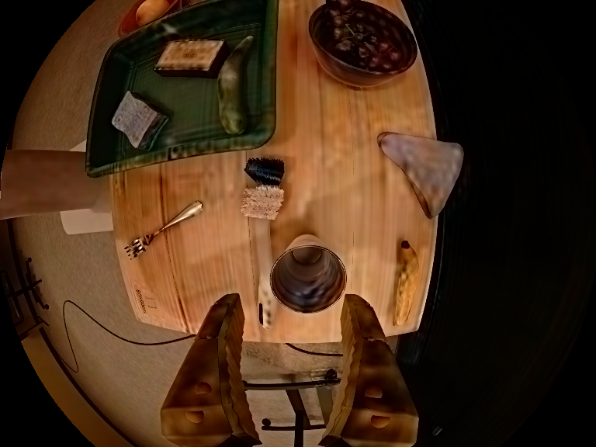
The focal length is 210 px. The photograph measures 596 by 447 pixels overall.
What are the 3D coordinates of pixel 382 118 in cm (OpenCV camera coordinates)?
(12.4, -15.5, 26.2)

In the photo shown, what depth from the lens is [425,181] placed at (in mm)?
264

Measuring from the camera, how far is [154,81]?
250 mm

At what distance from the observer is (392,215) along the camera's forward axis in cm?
28.4

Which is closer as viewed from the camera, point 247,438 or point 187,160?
point 247,438

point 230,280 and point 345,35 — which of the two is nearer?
point 345,35

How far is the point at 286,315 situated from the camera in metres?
0.315

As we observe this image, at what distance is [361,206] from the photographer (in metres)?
0.284

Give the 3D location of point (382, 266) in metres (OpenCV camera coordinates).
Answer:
(0.131, 0.066, 0.297)

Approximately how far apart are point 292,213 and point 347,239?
86 mm

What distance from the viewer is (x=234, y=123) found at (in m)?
0.234

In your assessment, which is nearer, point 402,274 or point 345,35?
point 345,35

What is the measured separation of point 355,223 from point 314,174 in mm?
90

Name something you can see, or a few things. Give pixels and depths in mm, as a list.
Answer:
- blue grey sponge (145, 115): 226 mm
- tall tapered cup (314, 285): 244 mm
- grey purple cloth (438, 173): 262 mm
- green vegetable (233, 104): 231 mm

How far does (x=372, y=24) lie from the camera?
0.189 meters

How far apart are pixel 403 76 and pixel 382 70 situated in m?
0.112

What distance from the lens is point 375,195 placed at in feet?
0.921

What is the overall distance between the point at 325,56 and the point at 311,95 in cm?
8.2
